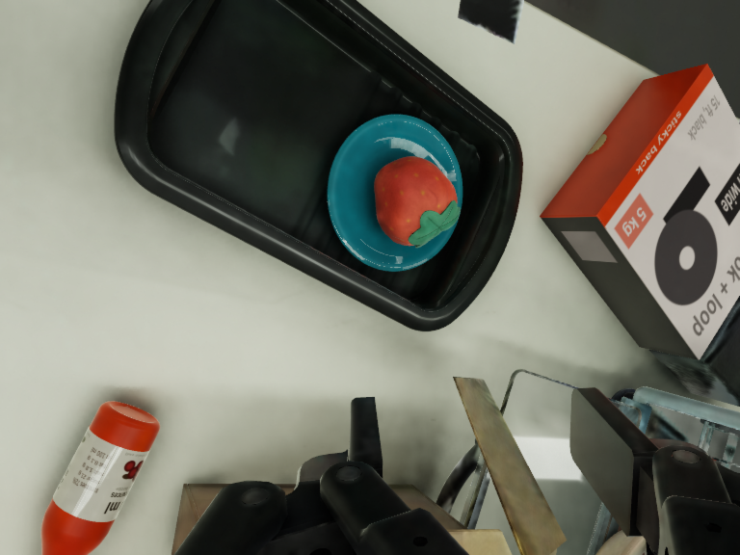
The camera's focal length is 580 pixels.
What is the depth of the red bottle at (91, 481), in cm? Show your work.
Actual span ~ 3.3 cm
Edge pixels: (66, 469), (125, 499)
Span in the image = sqrt((125 - 66)**2 + (499 - 469)**2) = 66 px
Distance = focal length * actual span / span in the image = 580 * 3.3 / 66 = 29.0 cm
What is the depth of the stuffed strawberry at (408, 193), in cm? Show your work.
Actual span ~ 5.3 cm
Edge pixels: (389, 163), (435, 235)
Span in the image = sqrt((435 - 389)**2 + (235 - 163)**2) = 85 px
Distance = focal length * actual span / span in the image = 580 * 5.3 / 85 = 36.2 cm
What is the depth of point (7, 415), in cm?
30.1
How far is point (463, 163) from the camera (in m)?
0.409
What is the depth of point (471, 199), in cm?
41.5
